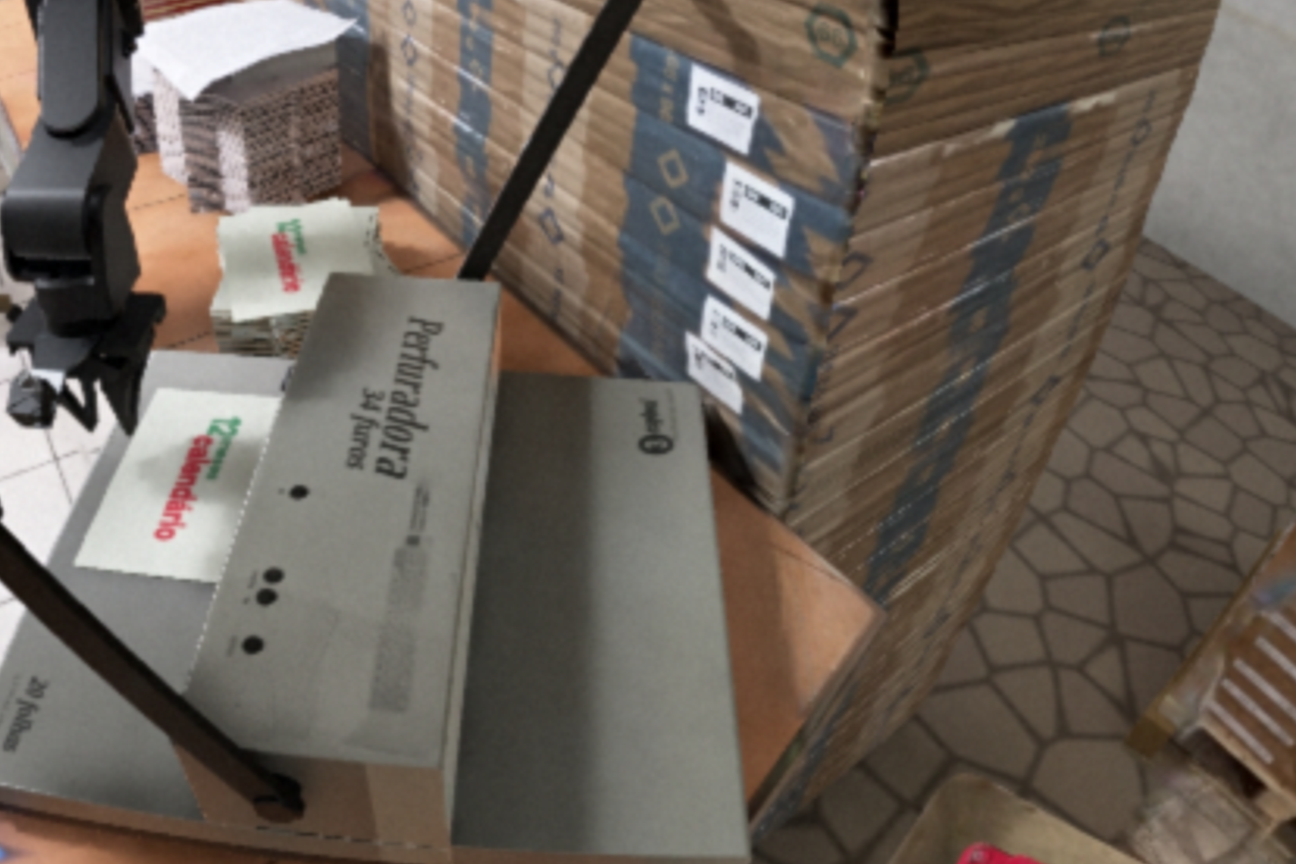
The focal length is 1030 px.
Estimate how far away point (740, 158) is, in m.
0.73
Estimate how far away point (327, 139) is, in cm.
115.7
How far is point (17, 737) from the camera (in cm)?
53.3
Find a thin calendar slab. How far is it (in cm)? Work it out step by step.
Position in the image: (270, 245)
Edges: (225, 270), (365, 249)
Size in the image = √((365 − 225)² + (270 − 249)²) = 142 px
Actual size ≈ 14.0 cm
Depth = focal length × actual size ÷ size in the image = 1030 × 14.0 ÷ 142 = 101.5 cm
